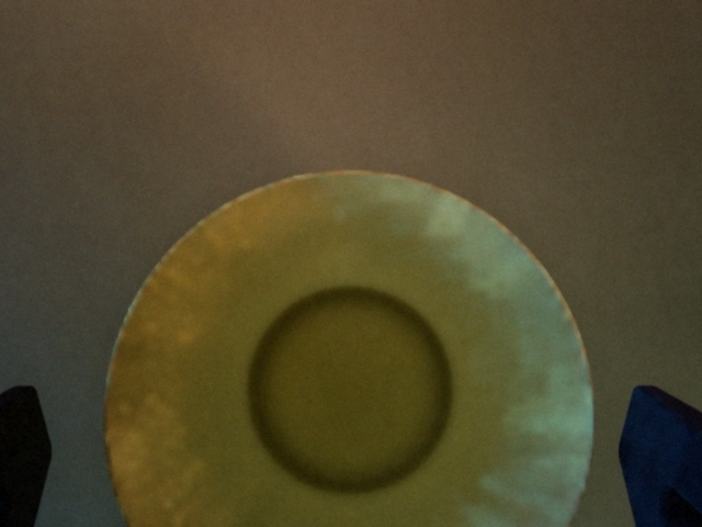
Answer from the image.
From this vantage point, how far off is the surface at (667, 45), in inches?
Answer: 8.1 inches.
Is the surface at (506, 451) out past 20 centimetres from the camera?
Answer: No.
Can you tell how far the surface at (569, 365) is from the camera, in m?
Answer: 0.119 metres.
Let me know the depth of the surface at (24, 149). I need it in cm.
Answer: 20.3 centimetres.
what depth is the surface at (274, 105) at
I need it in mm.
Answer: 205 millimetres.
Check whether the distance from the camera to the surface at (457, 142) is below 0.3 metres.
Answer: Yes.
